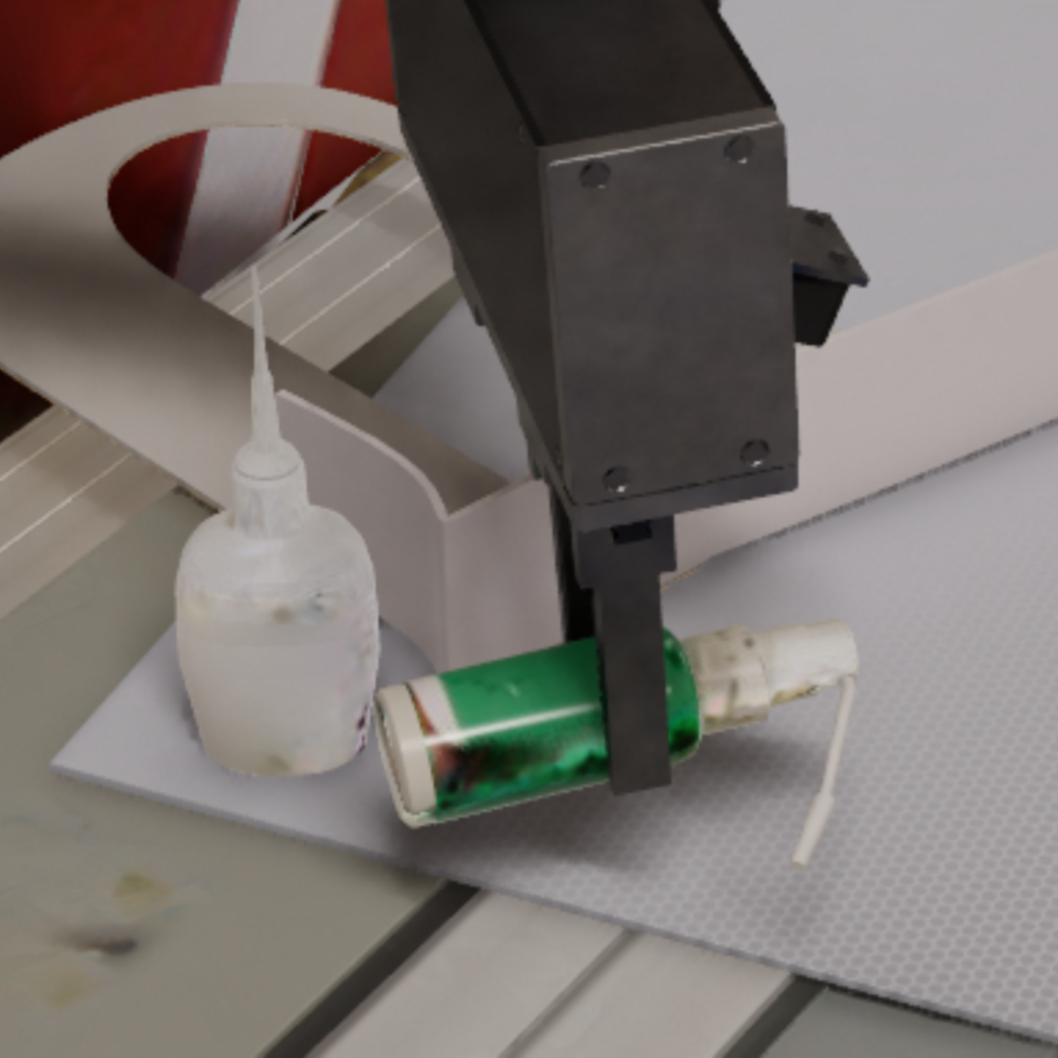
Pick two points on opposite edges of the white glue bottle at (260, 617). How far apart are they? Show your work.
Real size ~ 4.5 cm
Edge pixels: (176, 617), (378, 617)
Apparent size = 378 - 176 = 202 px
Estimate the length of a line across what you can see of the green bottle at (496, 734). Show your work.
Real size ~ 3.0 cm
Edge pixels: (480, 663), (513, 803)
Apparent size = sqrt((513 - 480)**2 + (803 - 663)**2) = 144 px
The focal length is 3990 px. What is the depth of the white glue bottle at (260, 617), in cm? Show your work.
Depth = focal length * real size / apparent size = 3990 * 4.5 / 202 = 88.9 cm
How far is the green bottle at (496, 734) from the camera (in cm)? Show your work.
Depth = focal length * real size / apparent size = 3990 * 3.0 / 144 = 83.1 cm
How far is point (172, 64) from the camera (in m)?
2.407
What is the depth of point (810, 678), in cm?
84.3
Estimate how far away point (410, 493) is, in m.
0.935
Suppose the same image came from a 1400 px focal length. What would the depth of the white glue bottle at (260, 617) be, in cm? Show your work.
Depth = focal length * real size / apparent size = 1400 * 4.5 / 202 = 31.2 cm
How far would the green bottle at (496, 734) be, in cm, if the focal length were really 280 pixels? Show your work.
Depth = focal length * real size / apparent size = 280 * 3.0 / 144 = 5.8 cm
